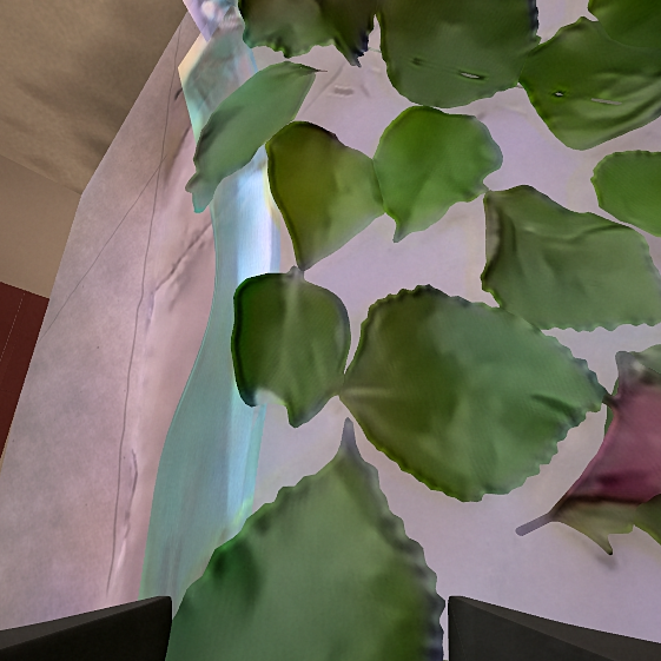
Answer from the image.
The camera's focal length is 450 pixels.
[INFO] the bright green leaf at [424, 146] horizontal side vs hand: right
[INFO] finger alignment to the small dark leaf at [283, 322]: 0in to the left, 3in up
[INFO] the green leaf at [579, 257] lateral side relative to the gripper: right
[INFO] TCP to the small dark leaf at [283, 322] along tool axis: 3in
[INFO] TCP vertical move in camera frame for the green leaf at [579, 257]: up
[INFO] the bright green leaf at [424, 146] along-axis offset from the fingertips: 5in
